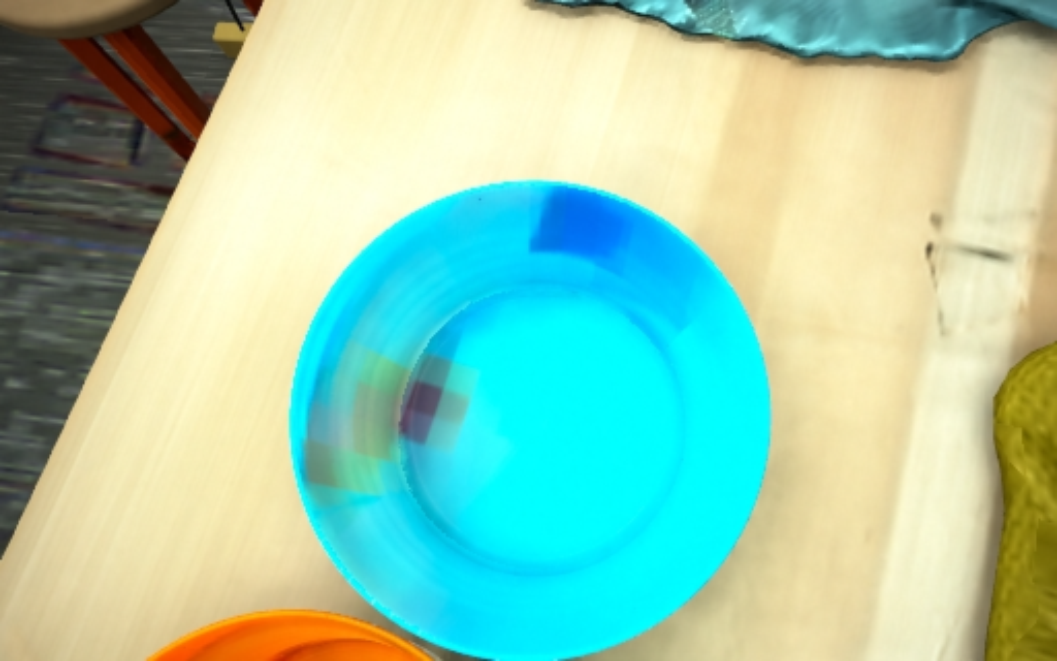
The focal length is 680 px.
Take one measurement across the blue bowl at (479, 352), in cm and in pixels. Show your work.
Physical size ≈ 11.9 cm
Edges: (289, 420), (770, 420)
Apparent size = 770 − 289 = 481 px
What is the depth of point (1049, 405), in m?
0.19
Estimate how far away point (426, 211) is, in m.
0.18
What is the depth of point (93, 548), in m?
0.22
